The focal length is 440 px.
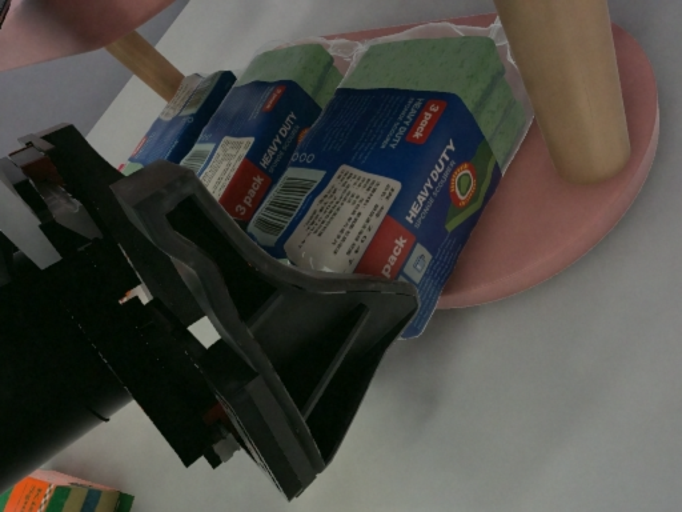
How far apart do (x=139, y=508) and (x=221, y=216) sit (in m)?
0.282

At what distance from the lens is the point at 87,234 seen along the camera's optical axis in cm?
10.0

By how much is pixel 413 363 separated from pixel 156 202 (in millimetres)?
169

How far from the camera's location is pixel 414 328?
0.198 m

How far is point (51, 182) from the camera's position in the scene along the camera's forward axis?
0.122 metres

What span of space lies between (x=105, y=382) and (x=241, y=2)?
62.6 cm

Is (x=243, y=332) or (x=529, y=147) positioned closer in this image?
(x=243, y=332)

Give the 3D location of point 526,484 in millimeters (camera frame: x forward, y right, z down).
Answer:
(169, 71, 88)

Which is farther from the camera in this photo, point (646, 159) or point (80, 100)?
point (80, 100)

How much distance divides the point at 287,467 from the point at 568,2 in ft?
0.501

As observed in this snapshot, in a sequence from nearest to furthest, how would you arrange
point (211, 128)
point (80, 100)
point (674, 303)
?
point (674, 303)
point (211, 128)
point (80, 100)

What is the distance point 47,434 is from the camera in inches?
4.57

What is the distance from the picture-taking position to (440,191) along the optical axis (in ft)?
0.599

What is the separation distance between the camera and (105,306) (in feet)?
0.351

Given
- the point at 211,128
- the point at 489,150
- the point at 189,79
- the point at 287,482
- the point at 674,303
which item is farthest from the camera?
the point at 189,79

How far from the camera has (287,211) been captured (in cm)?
19.5

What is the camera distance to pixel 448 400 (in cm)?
20.1

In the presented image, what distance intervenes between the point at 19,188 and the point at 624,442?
202 millimetres

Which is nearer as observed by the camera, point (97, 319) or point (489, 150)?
point (97, 319)

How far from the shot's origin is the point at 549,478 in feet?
0.545

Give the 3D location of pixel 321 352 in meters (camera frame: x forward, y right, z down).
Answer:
(0.140, -0.006, 0.031)

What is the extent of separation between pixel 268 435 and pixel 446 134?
12.8cm

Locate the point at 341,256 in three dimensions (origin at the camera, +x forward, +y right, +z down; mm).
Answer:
(167, 0, 0)
